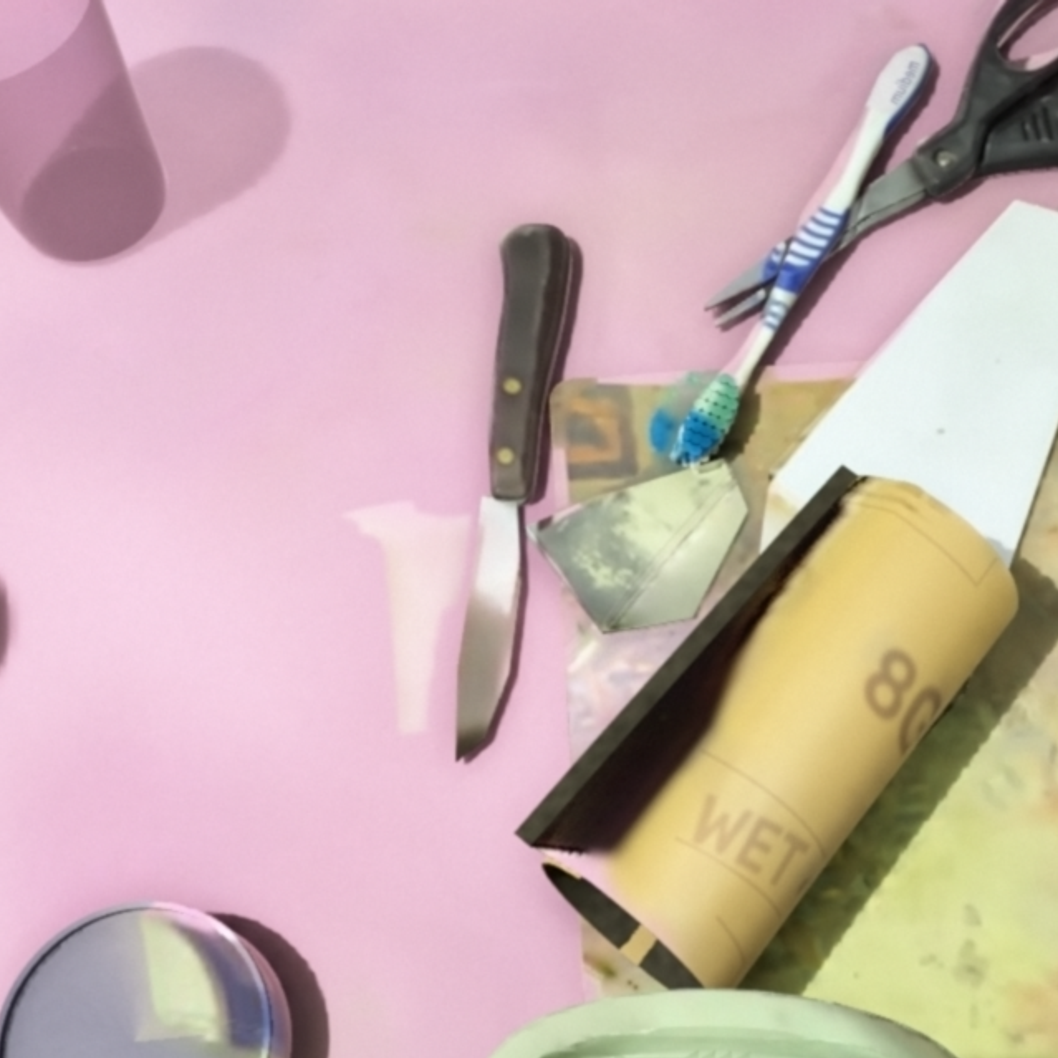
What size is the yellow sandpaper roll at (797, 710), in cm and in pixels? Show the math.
Actual span ≈ 14.4 cm
Endpoints: (602, 935), (965, 518)
Span in the image = √((965 − 602)² + (935 − 518)²) = 553 px
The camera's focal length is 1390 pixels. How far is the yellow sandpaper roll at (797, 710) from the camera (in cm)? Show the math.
Depth = focal length × actual span ÷ span in the image = 1390 × 14.4 ÷ 553 = 36.2 cm
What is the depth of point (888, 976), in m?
0.365
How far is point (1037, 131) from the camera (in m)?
0.458
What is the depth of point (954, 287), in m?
0.440
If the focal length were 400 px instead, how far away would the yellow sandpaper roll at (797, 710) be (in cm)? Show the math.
Depth = focal length × actual span ÷ span in the image = 400 × 14.4 ÷ 553 = 10.4 cm
